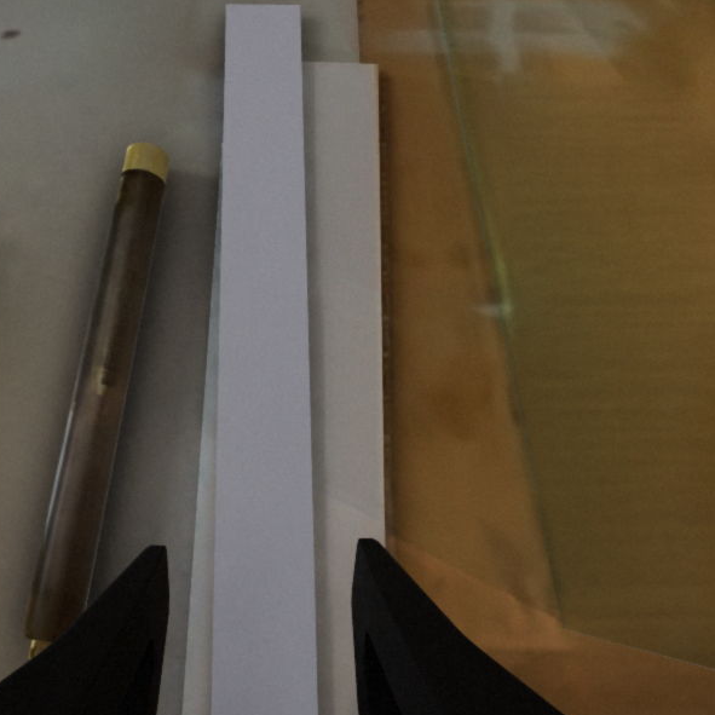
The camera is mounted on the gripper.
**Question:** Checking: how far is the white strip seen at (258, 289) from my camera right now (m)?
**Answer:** About 0.178 m from the camera.

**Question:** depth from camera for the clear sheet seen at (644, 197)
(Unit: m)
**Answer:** 0.208 m or so.

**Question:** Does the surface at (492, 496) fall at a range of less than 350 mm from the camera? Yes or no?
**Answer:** Yes

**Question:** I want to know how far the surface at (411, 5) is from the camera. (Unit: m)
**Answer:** 0.226 m from the camera.

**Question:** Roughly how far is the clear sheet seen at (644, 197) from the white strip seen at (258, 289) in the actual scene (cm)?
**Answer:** It's about 11.7 cm.

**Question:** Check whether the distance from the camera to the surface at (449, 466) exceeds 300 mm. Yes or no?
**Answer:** No

